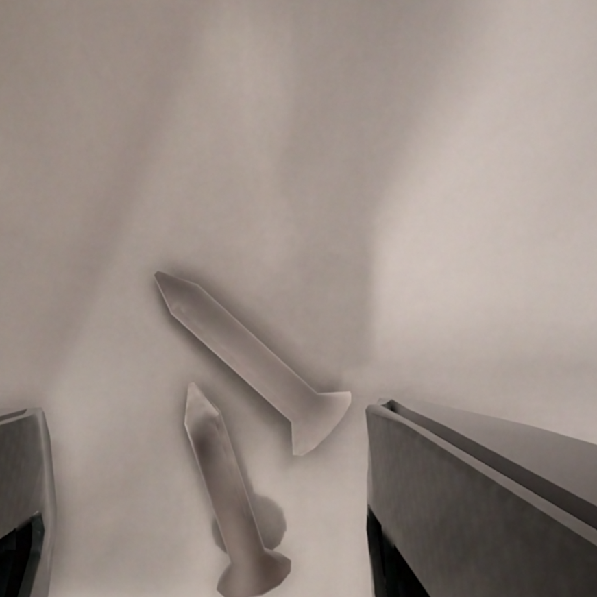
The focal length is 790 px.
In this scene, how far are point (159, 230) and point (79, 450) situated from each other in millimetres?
29

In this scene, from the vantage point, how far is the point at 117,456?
96 mm

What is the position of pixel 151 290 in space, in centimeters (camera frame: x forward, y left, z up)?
(8.9, 1.7, 0.1)

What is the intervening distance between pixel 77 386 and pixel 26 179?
0.025 m

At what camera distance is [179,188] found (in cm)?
8.6

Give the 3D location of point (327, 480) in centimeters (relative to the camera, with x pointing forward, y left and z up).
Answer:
(9.8, -0.4, -2.2)

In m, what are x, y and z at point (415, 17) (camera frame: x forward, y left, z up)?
(0.081, -0.012, 0.029)

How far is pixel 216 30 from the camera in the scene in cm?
8.1

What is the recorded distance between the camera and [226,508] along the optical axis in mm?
92

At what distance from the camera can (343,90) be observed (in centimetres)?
8.3

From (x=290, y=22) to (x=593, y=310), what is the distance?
4.7cm

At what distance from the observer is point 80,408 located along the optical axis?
94 millimetres

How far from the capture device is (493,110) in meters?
0.085

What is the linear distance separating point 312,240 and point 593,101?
0.108 ft

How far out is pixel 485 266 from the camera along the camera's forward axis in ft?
0.294

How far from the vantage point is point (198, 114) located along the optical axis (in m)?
0.084
